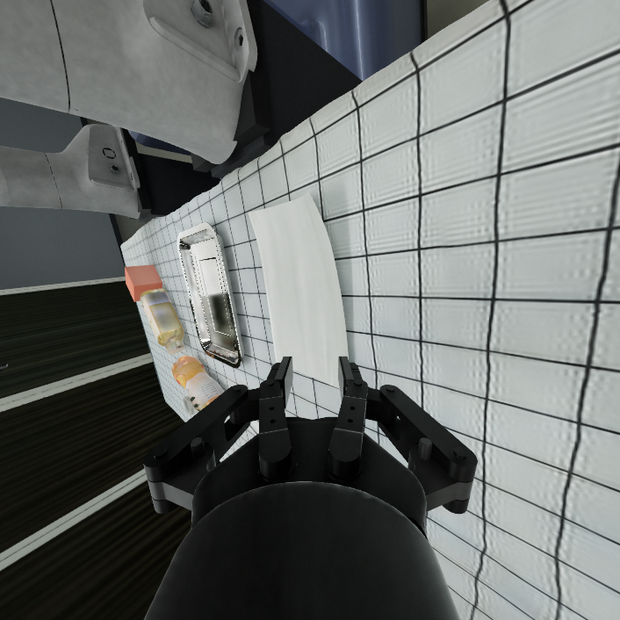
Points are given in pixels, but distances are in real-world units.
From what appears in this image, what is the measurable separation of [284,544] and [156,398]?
1.441 m

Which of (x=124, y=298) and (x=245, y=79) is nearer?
(x=245, y=79)

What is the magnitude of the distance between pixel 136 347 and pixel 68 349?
25.3 centimetres

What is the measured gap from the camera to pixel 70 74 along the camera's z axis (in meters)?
0.198

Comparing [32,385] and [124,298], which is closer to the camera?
[32,385]

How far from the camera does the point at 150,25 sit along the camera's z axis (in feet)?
0.655

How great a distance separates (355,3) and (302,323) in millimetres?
664

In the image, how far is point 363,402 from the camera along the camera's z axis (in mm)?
119

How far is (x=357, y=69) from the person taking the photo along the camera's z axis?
50.5 cm

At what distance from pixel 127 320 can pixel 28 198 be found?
989 mm

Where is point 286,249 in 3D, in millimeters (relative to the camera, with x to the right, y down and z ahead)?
(-27, -73, 292)

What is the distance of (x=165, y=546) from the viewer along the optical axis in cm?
90.9

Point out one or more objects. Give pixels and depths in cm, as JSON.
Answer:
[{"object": "orange drink bottle", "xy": [189, 365], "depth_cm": 58.4}, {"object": "metallic tray", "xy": [205, 242], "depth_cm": 44.1}, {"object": "yellow drink bottle", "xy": [168, 329], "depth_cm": 63.2}, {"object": "white sheet", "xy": [315, 337], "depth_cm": 29.0}]

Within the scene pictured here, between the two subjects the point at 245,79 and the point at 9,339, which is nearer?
the point at 245,79

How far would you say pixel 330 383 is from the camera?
0.953 ft

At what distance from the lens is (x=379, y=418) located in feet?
0.451

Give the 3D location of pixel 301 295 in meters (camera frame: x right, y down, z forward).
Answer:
(-0.009, -0.017, 0.290)

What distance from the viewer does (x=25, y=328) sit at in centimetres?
114.3
